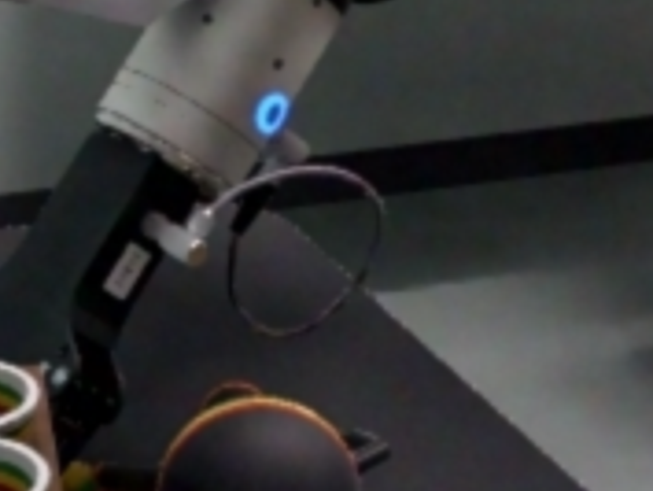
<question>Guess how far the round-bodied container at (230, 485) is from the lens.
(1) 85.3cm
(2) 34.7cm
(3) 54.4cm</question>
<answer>3</answer>
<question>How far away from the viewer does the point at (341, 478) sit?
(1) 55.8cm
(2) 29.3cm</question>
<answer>1</answer>
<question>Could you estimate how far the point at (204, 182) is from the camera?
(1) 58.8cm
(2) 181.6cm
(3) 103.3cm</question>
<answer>1</answer>
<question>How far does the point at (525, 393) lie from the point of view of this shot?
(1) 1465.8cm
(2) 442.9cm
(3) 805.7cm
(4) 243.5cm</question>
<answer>4</answer>
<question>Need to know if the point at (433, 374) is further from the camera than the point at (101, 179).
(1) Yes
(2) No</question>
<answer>1</answer>
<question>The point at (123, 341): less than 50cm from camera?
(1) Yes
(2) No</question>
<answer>2</answer>
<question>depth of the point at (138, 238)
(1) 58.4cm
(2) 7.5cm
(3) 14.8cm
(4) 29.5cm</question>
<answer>1</answer>
